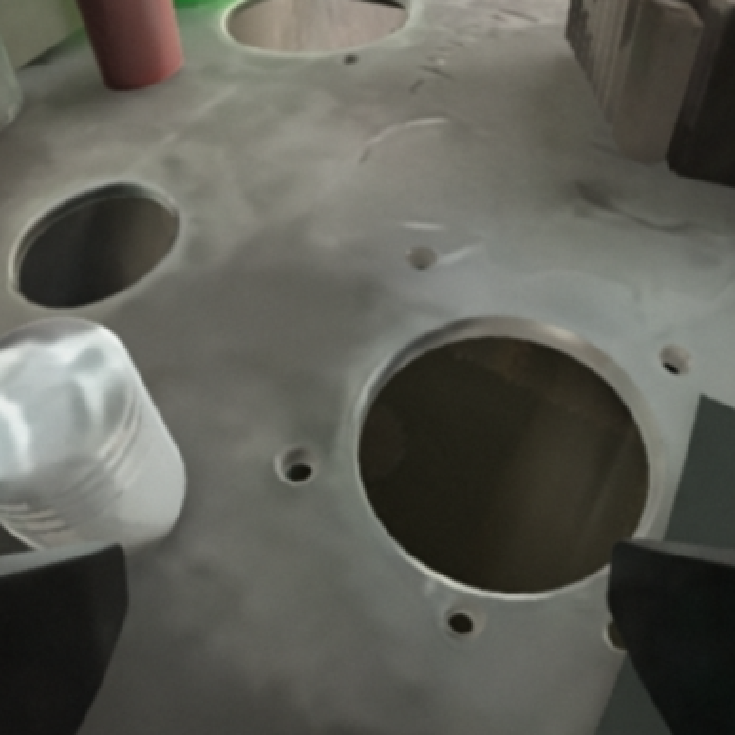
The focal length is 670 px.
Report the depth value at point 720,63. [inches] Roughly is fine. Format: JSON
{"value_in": 7}
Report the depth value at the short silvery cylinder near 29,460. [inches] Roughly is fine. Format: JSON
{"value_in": 4}
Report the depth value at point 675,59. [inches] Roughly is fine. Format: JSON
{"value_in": 7}
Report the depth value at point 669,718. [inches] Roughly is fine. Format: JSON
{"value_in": 3}
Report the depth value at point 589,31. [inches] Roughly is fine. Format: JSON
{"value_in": 9}
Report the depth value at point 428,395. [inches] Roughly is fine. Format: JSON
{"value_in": 17}
